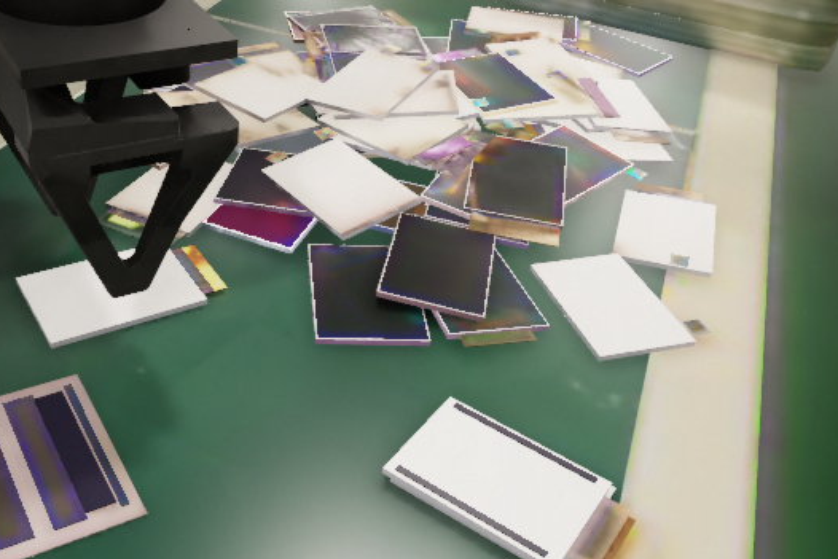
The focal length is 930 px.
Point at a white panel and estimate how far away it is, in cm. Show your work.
Position in the image: (528, 489)
Opposite edges: (417, 430), (611, 546)
Size in pixels = sqrt((611 - 417)**2 + (546 - 430)**2) = 226 px
True size ~ 7.3 cm
Depth = focal length * true size / size in pixels = 930 * 7.3 / 226 = 30.0 cm
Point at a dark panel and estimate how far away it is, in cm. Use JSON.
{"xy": [515, 317], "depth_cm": 37.9}
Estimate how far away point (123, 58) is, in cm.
26.5
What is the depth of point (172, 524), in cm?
28.9
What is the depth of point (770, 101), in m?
0.572
